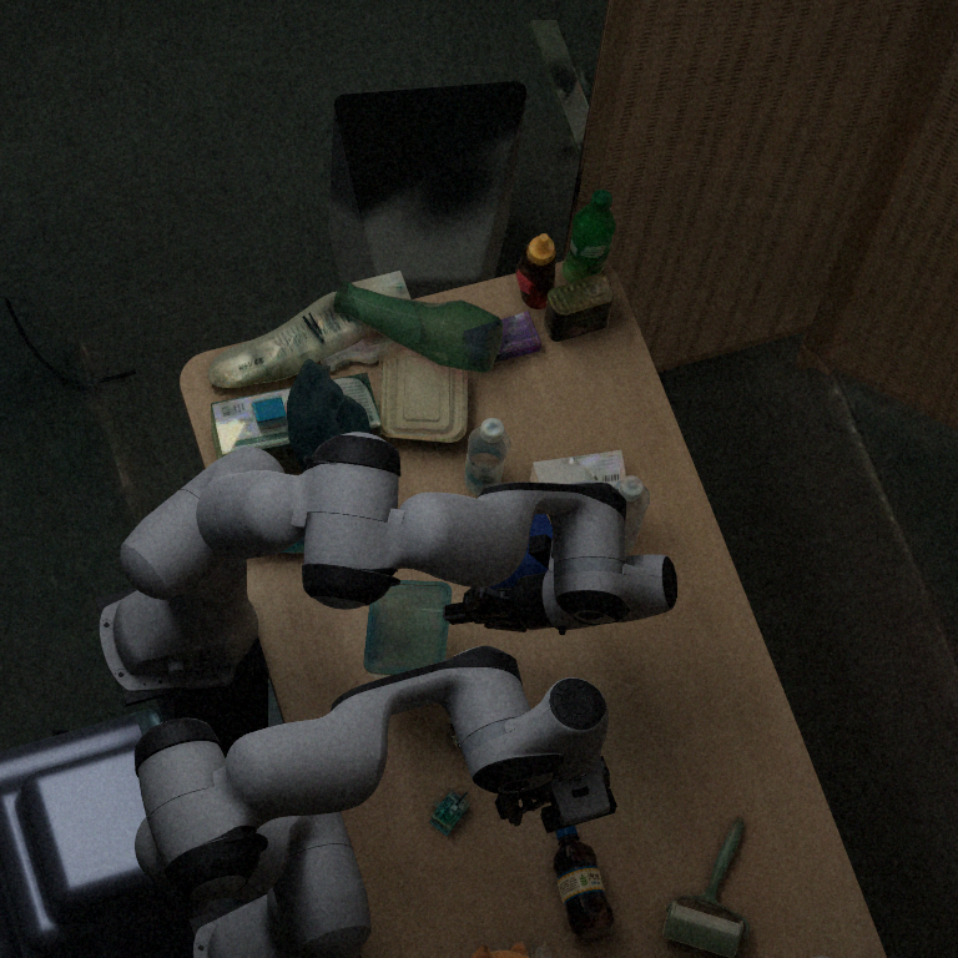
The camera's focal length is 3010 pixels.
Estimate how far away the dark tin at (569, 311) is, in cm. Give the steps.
True size ≈ 11.5 cm
Endpoints: (544, 320), (613, 296)
Size in the image = √((613 - 544)² + (320 - 296)²) = 73 px
Depth = focal length × true size / size in the image = 3010 × 11.5 / 73 = 474.2 cm
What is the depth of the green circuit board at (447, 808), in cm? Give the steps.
True size ≈ 5.5 cm
Endpoints: (434, 826), (458, 795)
Size in the image = √((458 - 434)² + (826 - 795)²) = 39 px
Depth = focal length × true size / size in the image = 3010 × 5.5 / 39 = 424.5 cm
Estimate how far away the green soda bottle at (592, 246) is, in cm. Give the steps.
True size ≈ 6.1 cm
Endpoints: (570, 240), (609, 251)
Size in the image = √((609 - 570)² + (251 - 240)²) = 41 px
Depth = focal length × true size / size in the image = 3010 × 6.1 / 41 = 447.8 cm
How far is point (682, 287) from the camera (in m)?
5.032
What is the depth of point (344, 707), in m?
3.526
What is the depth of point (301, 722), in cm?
348.2
